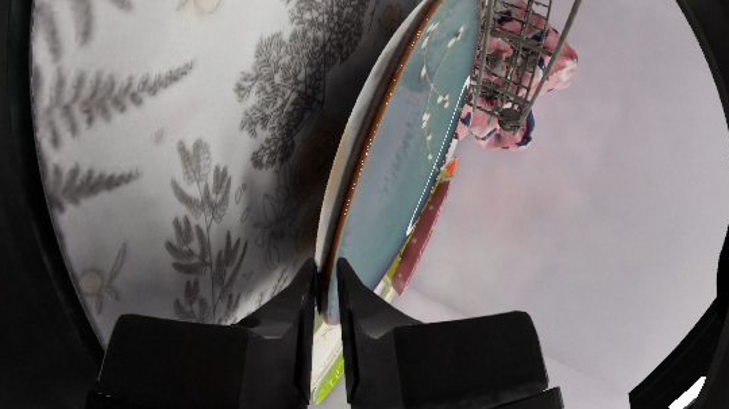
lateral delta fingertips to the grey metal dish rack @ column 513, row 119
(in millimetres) That's 235 mm right.
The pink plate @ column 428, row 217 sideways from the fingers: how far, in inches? That's 4.8 in right.
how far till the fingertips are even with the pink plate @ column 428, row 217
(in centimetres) 15.3 cm in the pointing direction.
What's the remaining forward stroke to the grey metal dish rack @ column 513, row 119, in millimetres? Something like 220 mm.
